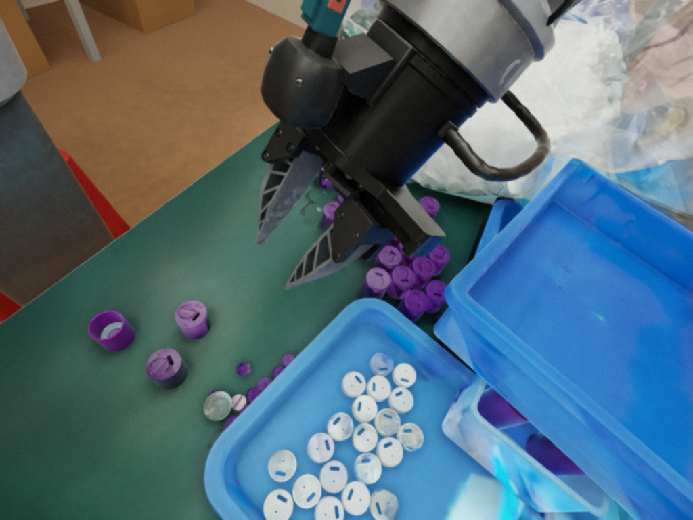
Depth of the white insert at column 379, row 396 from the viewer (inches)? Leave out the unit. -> 12.8
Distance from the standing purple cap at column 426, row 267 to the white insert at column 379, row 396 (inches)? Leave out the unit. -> 6.0
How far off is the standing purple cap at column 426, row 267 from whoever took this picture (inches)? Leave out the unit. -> 15.6
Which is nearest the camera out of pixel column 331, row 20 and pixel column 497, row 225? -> pixel column 331, row 20
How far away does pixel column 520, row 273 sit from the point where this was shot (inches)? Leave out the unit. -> 14.6
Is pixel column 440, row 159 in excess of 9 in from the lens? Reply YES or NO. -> YES
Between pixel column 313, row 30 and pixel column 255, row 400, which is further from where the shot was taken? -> pixel column 255, row 400
